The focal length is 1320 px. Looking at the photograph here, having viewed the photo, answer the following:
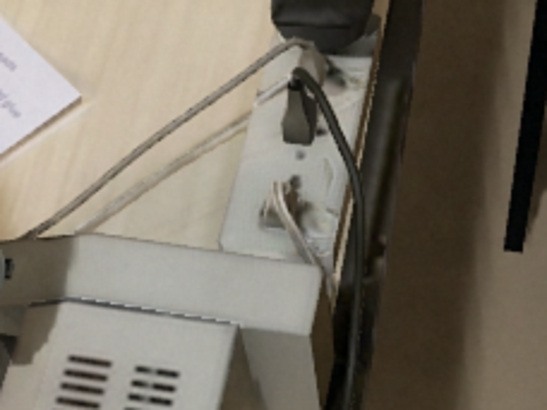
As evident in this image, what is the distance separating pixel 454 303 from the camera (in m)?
1.495

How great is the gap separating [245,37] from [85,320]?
0.275m

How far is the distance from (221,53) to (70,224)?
143 mm

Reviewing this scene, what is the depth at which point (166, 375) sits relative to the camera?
572 mm

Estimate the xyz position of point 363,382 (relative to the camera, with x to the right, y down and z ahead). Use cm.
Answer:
(4.7, 9.2, 68.1)

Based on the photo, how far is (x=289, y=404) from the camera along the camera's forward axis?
649 millimetres

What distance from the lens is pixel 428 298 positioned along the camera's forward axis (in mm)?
1501

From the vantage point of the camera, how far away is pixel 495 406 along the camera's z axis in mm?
1426

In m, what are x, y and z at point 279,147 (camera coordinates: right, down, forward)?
(0.003, -0.032, 0.732)

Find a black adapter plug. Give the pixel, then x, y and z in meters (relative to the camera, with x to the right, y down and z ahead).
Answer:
(310, 8), at (0.021, -0.109, 0.734)

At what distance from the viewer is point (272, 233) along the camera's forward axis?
70.3 centimetres

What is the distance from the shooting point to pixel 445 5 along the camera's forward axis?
172.2 centimetres

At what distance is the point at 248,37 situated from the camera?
0.806 m
